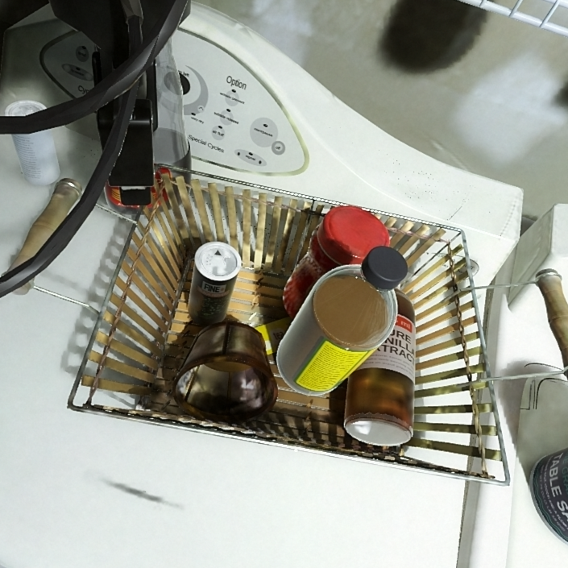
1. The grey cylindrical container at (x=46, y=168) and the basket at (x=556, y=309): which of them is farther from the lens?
That's the grey cylindrical container.
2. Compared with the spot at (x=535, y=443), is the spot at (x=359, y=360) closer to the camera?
Yes
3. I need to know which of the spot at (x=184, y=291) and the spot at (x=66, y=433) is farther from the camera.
That would be the spot at (x=184, y=291).
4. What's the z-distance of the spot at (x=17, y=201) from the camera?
The depth is 524 mm.
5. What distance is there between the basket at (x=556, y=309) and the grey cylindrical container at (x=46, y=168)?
That's roughly 535 mm.
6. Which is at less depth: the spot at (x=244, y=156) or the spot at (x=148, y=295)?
The spot at (x=148, y=295) sits closer.
